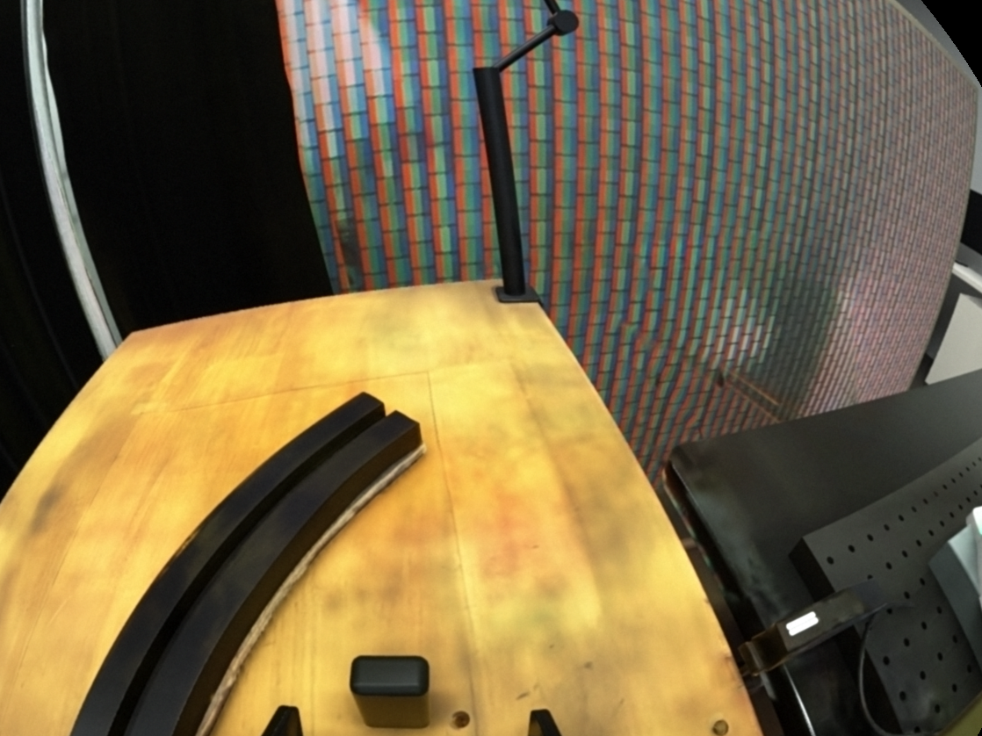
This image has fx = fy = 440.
Query: Find the left/right offset of point (79, 601) relative to the tips of the gripper. Use cm.
Result: Left: 24 centimeters
Query: Operator question: is the black curved track at (156, 707) to the gripper's left in this view?
Result: Yes
Query: sideways offset point (502, 307) vs gripper
Use cm.
Result: Right: 9 centimeters
Query: how about the black curved track at (156, 707), up or down from the gripper axis in the gripper cam?
Result: Down
